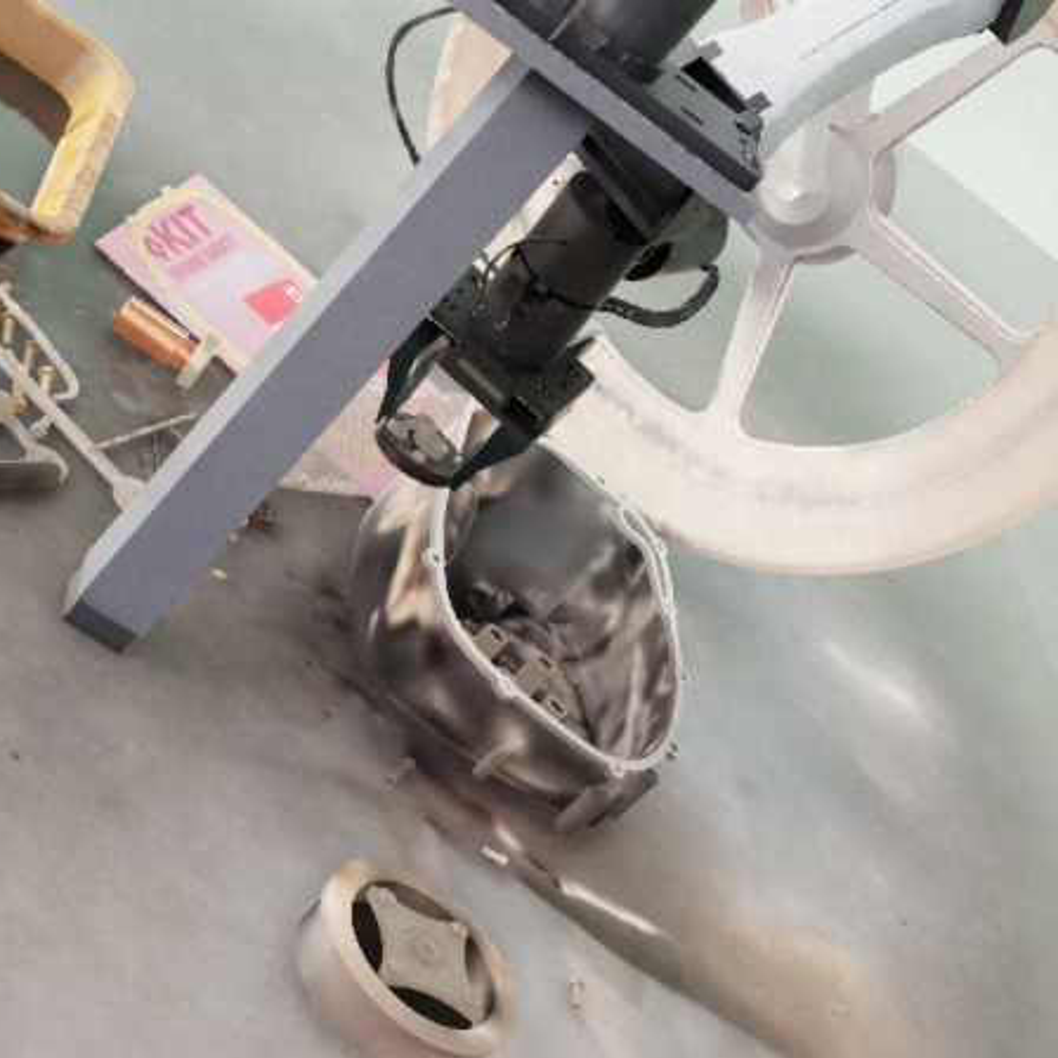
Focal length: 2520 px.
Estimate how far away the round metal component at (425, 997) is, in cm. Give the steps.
True span ≈ 11.6 cm
Edges: (321, 893), (485, 1057)
Span in pixels = √((485 - 321)² + (1057 - 893)²) = 232 px
Distance = focal length · true span / span in pixels = 2520 · 11.6 / 232 = 126.0 cm
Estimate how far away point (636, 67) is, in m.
1.166
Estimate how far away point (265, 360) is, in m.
1.288
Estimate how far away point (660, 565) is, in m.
1.679
